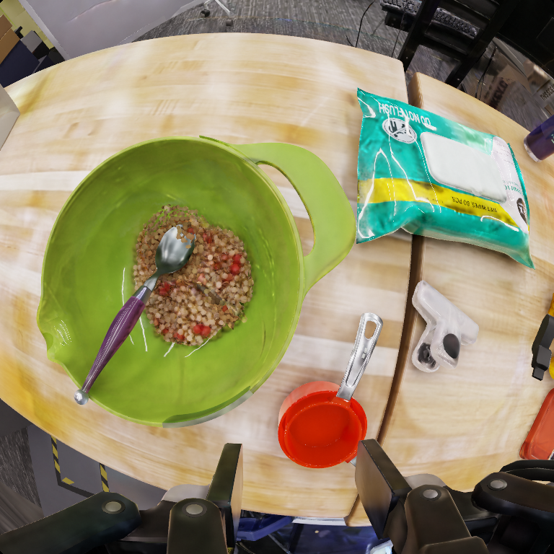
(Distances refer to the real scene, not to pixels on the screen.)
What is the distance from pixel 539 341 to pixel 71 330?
0.867 feet

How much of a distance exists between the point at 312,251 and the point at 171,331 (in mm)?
142

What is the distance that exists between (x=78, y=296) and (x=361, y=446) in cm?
22.2

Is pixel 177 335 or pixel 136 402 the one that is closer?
pixel 136 402

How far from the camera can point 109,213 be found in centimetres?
19.2

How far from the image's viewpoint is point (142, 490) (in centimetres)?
107.2

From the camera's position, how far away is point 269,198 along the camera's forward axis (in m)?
0.170

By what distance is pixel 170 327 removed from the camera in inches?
8.52

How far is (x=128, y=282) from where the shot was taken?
0.219 metres

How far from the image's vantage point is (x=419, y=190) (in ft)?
0.646

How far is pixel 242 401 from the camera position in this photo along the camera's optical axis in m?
0.136

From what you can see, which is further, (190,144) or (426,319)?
(426,319)

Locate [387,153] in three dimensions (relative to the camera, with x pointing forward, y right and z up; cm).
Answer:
(20.6, 9.8, 10.9)

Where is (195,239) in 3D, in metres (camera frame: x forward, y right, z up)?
(0.221, -0.070, 0.032)

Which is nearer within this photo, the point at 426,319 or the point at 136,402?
the point at 136,402

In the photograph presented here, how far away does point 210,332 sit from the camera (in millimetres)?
213

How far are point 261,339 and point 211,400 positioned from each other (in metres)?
0.057
